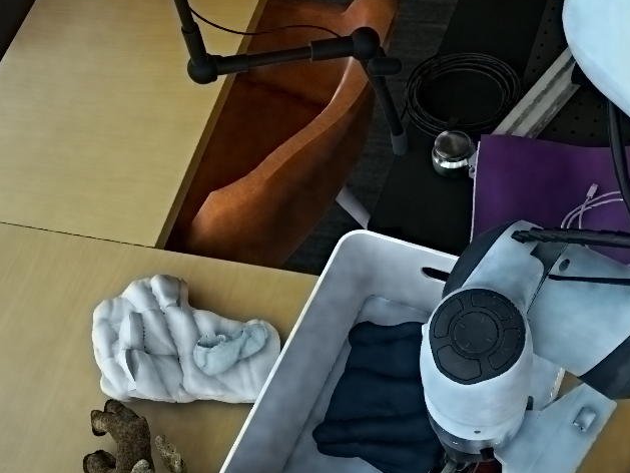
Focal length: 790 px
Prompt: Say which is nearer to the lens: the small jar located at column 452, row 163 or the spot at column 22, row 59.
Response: the small jar located at column 452, row 163

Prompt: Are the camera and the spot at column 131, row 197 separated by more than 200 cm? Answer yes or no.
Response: no

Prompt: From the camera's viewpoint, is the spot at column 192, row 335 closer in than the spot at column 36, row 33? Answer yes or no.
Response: yes

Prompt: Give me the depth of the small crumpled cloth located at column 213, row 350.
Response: approximately 100 cm

